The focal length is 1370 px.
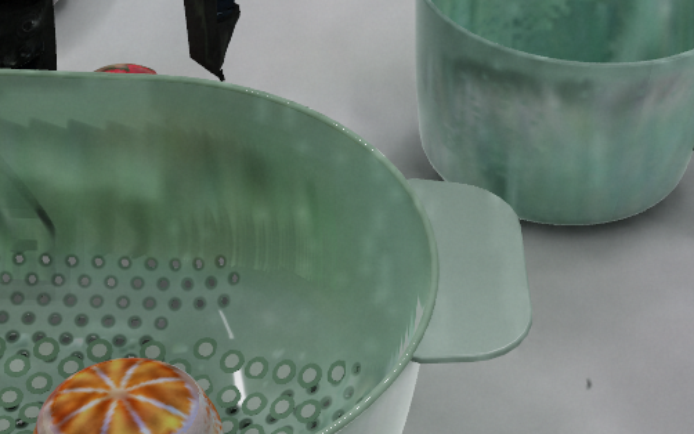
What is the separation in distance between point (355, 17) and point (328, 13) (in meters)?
0.014

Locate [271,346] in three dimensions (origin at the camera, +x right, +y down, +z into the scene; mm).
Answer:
(-25, 43, 456)

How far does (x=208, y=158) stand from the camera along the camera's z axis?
0.451 m

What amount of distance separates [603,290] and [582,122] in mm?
64

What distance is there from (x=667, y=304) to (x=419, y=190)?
0.154 meters

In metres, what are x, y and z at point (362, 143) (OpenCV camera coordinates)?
(0.005, -0.022, 0.412)

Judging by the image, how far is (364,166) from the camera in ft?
1.361

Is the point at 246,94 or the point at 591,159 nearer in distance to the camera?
the point at 246,94

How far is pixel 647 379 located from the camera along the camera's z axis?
47.7cm

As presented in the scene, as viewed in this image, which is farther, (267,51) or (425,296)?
(267,51)

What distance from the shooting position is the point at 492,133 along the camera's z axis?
0.515m

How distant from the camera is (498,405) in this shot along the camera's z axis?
0.464 m

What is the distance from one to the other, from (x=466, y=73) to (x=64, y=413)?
0.659ft

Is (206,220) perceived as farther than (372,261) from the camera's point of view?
Yes

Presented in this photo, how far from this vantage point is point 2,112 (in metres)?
0.445

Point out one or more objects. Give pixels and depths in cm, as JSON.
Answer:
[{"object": "green cup", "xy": [604, 69], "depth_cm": 48.3}]

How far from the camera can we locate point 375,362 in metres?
0.424

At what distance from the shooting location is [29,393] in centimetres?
45.2
